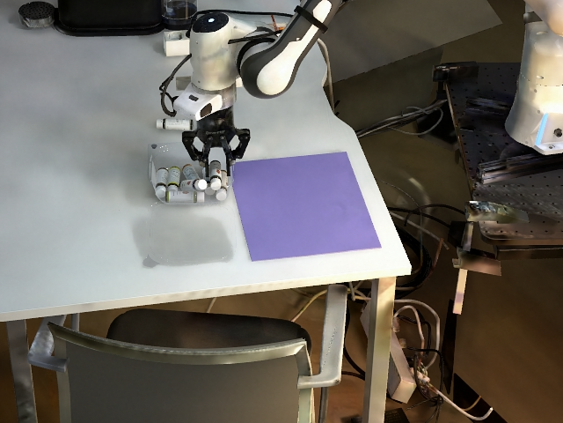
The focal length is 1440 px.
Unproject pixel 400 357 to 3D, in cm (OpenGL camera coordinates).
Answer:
(29.3, -35.8, -354.5)

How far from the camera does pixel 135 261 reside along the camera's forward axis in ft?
9.107

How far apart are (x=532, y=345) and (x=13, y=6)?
5.129 feet

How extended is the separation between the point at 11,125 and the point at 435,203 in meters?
1.476

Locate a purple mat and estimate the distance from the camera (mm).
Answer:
(274,200), 2933 mm

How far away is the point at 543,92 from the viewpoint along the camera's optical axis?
9.546 ft

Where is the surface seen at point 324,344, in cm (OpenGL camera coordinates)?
(8.0, -24.8, -269.8)

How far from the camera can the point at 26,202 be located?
2919mm

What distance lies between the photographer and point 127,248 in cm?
280.7

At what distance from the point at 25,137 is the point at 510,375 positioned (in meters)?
1.360

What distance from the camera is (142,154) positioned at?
10.031 ft

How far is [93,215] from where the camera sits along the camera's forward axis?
288.8cm

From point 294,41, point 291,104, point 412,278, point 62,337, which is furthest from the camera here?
point 412,278

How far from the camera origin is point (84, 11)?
341.5 cm

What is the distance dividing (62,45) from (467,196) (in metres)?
1.373

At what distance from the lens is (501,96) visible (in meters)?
3.204

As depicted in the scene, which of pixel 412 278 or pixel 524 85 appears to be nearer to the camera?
pixel 524 85

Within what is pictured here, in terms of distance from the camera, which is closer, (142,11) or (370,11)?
(142,11)
